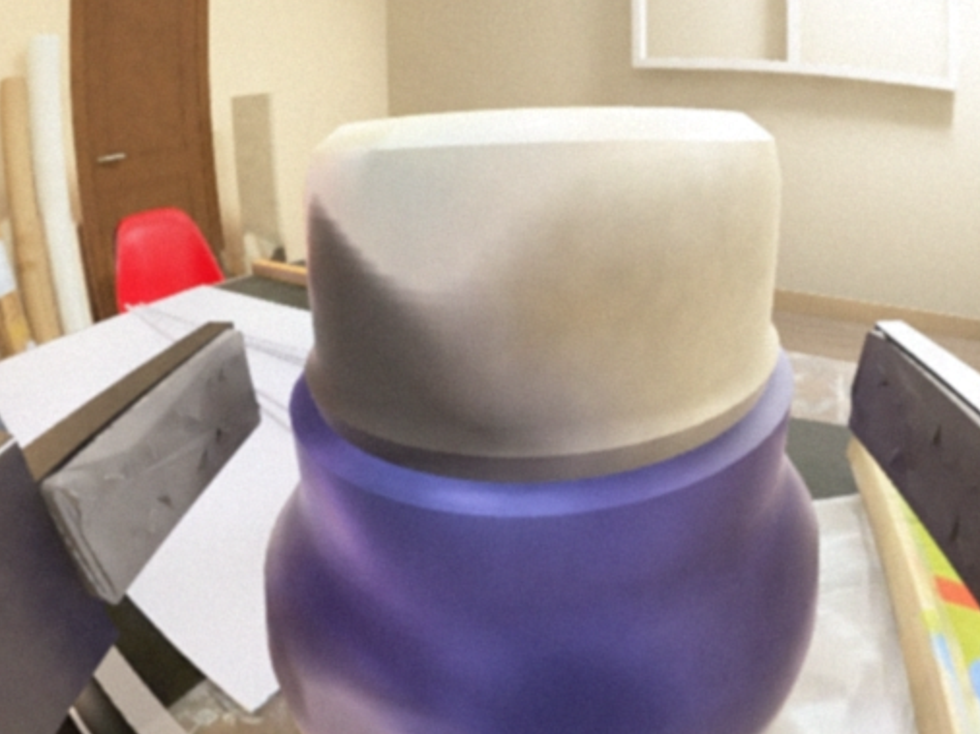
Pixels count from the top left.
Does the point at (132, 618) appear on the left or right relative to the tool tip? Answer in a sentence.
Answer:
To bring the tool in line with the point at (132, 618), nudge it left.
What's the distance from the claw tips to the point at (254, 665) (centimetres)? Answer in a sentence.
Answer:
Measured from the fingertips, the point at (254, 665) is 34.4 cm away.
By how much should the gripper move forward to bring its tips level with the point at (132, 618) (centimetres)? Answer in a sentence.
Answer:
Projected onto the approach axis, the distance from the fingertips to the point at (132, 618) comes to 11.9 cm.
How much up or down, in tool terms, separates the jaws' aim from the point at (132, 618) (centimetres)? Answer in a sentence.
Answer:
For the arm to point straight at the point at (132, 618), its up/down shift in the gripper's own frame is 27.2 cm down.
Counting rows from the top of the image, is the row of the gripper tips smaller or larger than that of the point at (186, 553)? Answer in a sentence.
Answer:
The row number is smaller for the gripper tips.
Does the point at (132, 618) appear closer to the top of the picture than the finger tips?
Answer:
No.
